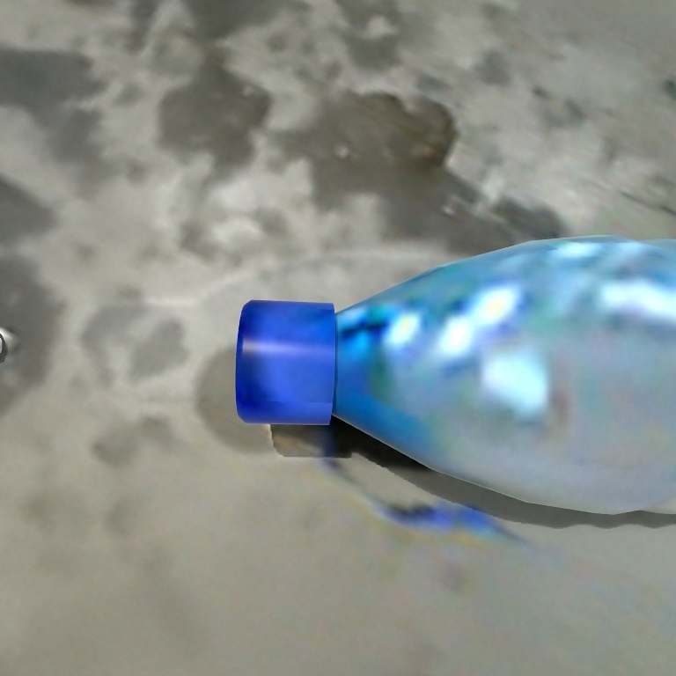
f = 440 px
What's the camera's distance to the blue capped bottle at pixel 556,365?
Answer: Approximately 4.1 inches.
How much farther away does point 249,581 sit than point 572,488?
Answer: Approximately 1.9 inches.
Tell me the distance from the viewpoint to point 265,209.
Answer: Approximately 7.5 inches.
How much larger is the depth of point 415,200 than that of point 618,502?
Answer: Approximately 3.3 inches.
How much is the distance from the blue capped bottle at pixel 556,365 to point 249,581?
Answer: Approximately 5.1 inches.
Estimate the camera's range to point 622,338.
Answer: Approximately 4.0 inches.
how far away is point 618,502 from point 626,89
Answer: Approximately 8.3 inches.
